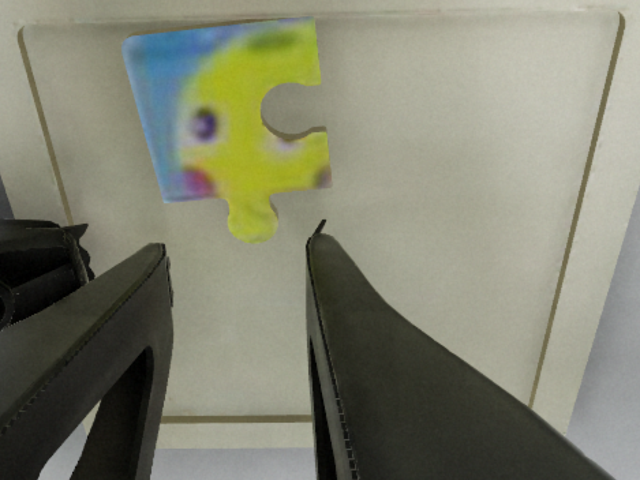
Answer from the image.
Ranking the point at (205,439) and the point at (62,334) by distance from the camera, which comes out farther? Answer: point at (205,439)
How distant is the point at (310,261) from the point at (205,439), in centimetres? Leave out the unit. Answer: 7.4
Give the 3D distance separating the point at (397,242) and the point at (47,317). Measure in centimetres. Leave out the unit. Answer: 6.6
